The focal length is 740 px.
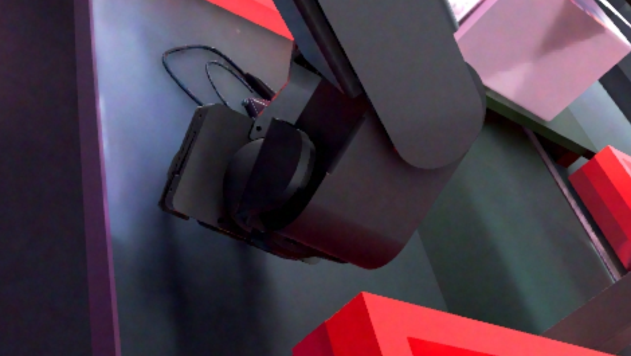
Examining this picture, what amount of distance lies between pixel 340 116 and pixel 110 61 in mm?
287

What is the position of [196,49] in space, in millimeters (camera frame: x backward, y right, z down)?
(-652, -105, -113)

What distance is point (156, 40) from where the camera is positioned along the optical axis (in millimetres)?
619

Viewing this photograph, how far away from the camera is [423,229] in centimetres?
70.0

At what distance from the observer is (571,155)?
107.5 centimetres

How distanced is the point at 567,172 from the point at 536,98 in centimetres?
17.9

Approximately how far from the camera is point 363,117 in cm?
31.8

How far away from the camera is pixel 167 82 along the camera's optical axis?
588 mm

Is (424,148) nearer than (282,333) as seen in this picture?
Yes

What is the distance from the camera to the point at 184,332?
1.411 feet

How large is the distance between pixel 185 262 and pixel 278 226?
0.146 meters

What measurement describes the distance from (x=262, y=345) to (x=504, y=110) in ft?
1.916

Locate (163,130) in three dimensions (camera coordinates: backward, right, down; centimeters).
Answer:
(-54.3, -11.2, -3.4)

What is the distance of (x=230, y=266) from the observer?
0.492m

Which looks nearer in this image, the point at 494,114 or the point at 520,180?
the point at 520,180

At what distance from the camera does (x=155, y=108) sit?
555 millimetres

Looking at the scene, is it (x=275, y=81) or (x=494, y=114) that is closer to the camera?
(x=275, y=81)
